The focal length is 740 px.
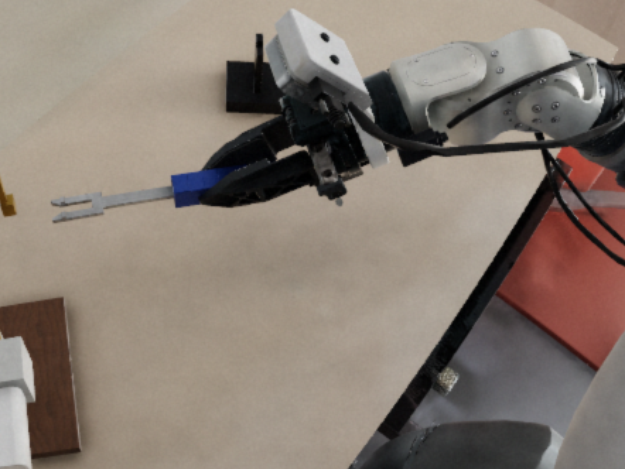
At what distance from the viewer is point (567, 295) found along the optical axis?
61.05 inches

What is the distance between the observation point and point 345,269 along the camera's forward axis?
587 mm

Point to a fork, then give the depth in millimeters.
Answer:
(183, 192), 471 millimeters

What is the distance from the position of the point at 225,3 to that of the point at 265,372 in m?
0.422

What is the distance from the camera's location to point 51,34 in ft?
2.325

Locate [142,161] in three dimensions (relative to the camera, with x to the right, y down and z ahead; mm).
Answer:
(-144, -64, 624)

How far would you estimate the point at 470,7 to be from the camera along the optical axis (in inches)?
32.11

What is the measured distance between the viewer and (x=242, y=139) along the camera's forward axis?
47.7 cm

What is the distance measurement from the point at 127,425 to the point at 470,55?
332 millimetres

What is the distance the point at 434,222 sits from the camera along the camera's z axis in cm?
62.7

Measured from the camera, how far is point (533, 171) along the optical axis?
67.9cm

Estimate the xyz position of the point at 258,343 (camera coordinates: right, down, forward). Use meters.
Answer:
(-0.040, 0.080, 0.539)

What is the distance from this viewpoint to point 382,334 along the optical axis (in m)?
0.558

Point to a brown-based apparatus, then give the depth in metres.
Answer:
[10, 339], 0.373 metres

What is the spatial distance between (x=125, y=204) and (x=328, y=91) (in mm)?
159
